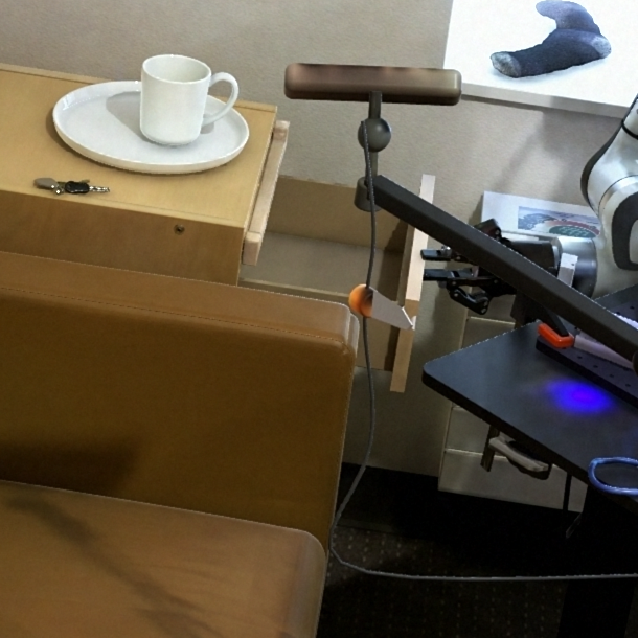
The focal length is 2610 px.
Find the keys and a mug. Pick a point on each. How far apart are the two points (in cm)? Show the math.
Keys: pixel (66, 186), depth: about 334.2 cm
Mug: pixel (181, 95), depth: about 344.1 cm
Difference across the image: about 19.2 cm
Depth difference = 344.1 - 334.2 = 9.9 cm
Distance = sqrt(difference across the image^2 + depth difference^2) = sqrt(19.2^2 + 9.9^2) = 21.6 cm
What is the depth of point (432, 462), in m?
4.016
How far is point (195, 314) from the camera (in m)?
3.180
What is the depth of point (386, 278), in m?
3.629
